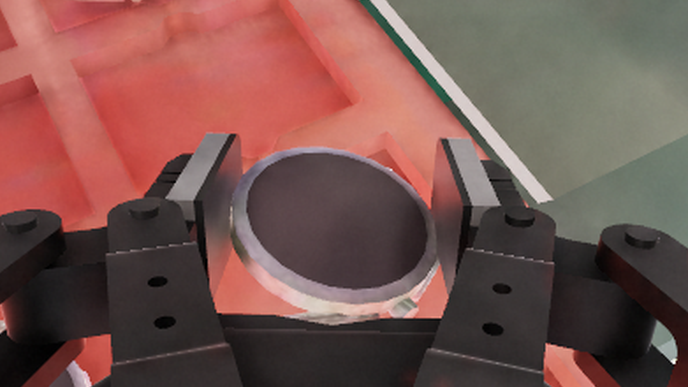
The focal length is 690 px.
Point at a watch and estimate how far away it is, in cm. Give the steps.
Location: (352, 204)
Edge pixels: (232, 243), (434, 225)
Apparent size = sqrt((434 - 232)^2 + (243 - 225)^2) = 203 px
Physical size ≈ 4.5 cm
Depth = focal length * physical size / apparent size = 690 * 4.5 / 203 = 15.3 cm
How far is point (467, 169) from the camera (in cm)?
13.5
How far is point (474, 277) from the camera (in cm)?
8.9
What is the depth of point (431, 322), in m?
0.092
